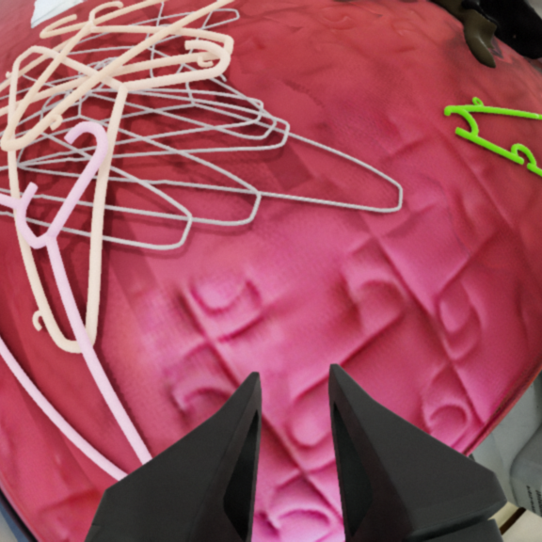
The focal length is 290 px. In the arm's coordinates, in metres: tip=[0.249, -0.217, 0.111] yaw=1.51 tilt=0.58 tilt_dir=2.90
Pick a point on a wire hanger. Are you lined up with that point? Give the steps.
Wire hanger: pixel (103, 237)
Where the gripper would land: (279, 355)
Gap right in the image: about -0.125 m
Gap up in the image: about 0.081 m
Image right, in the arm's axes = (cos(yaw), sin(yaw)) = (cos(1.51), sin(1.51)) = (0.061, 0.998)
Image up, in the arm's axes = (-sin(yaw), cos(yaw)) = (-0.998, 0.061)
Move = gap right * image right + gap up * image up = -0.125 * (0.061, 0.998) + 0.081 * (-0.998, 0.061) = (-0.088, -0.120) m
Target = tip + move = (0.249, -0.217) + (-0.088, -0.120) = (0.161, -0.337) m
Distance to move = sqrt((-0.088)^2 + (-0.120)^2) = 0.149 m
Lined up (within 0.02 m)? 0.149 >= 0.02, so no
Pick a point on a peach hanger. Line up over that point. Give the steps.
Peach hanger: pixel (154, 39)
Where the gripper would land: (279, 355)
Gap right in the image: about -0.115 m
Gap up in the image: about 0.275 m
Image right, in the arm's axes = (cos(yaw), sin(yaw)) = (cos(1.51), sin(1.51)) = (0.061, 0.998)
Image up, in the arm's axes = (-sin(yaw), cos(yaw)) = (-0.998, 0.061)
Move = gap right * image right + gap up * image up = -0.115 * (0.061, 0.998) + 0.275 * (-0.998, 0.061) = (-0.281, -0.098) m
Target = tip + move = (0.249, -0.217) + (-0.281, -0.098) = (-0.032, -0.315) m
Distance to move = sqrt((-0.281)^2 + (-0.098)^2) = 0.298 m
Already lined up (within 0.02 m)? 0.298 >= 0.02, so no
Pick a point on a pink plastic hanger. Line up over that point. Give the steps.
Pink plastic hanger: pixel (73, 314)
Where the gripper would land: (279, 355)
Gap right in the image: about -0.138 m
Gap up in the image: about 0.026 m
Image right, in the arm's axes = (cos(yaw), sin(yaw)) = (cos(1.51), sin(1.51)) = (0.061, 0.998)
Image up, in the arm's axes = (-sin(yaw), cos(yaw)) = (-0.998, 0.061)
Move = gap right * image right + gap up * image up = -0.138 * (0.061, 0.998) + 0.026 * (-0.998, 0.061) = (-0.034, -0.136) m
Target = tip + move = (0.249, -0.217) + (-0.034, -0.136) = (0.215, -0.353) m
Distance to move = sqrt((-0.034)^2 + (-0.136)^2) = 0.140 m
Already lined up (within 0.02 m)? 0.140 >= 0.02, so no
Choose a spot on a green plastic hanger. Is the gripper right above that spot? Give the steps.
Green plastic hanger: pixel (464, 110)
Where the gripper would land: (279, 355)
Gap right in the image: about 0.209 m
Gap up in the image: about 0.235 m
Image right, in the arm's axes = (cos(yaw), sin(yaw)) = (cos(1.51), sin(1.51)) = (0.061, 0.998)
Image up, in the arm's axes = (-sin(yaw), cos(yaw)) = (-0.998, 0.061)
Move = gap right * image right + gap up * image up = 0.209 * (0.061, 0.998) + 0.235 * (-0.998, 0.061) = (-0.222, 0.223) m
Target = tip + move = (0.249, -0.217) + (-0.222, 0.223) = (0.027, 0.006) m
Distance to move = sqrt((-0.222)^2 + 0.223^2) = 0.315 m
Lined up (within 0.02 m)? 0.315 >= 0.02, so no
